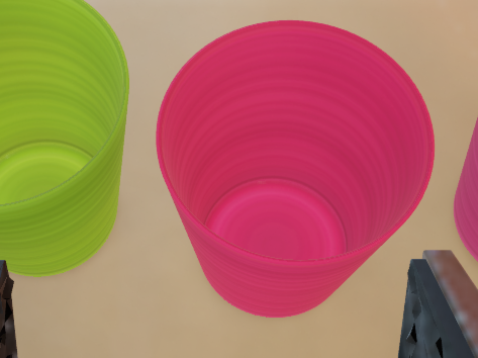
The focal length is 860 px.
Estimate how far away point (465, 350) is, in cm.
10.0
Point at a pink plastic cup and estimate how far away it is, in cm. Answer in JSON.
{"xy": [273, 209], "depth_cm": 31.2}
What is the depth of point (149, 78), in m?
0.336
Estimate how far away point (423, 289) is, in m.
0.113
